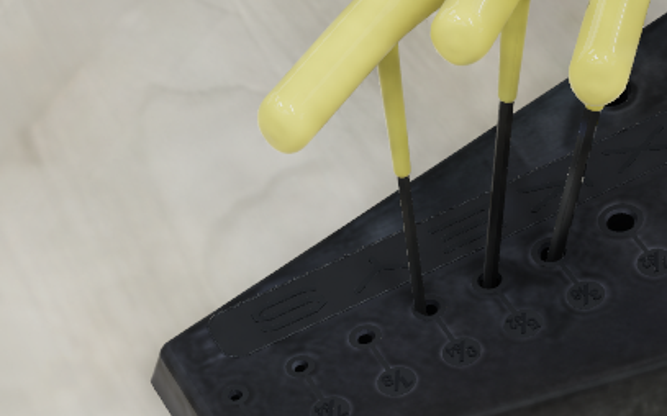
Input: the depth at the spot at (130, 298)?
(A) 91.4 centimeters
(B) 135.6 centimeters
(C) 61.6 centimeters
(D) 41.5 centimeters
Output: A
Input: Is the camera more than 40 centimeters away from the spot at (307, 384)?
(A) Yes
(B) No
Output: A
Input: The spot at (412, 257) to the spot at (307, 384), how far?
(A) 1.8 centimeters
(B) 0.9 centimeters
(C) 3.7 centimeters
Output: C
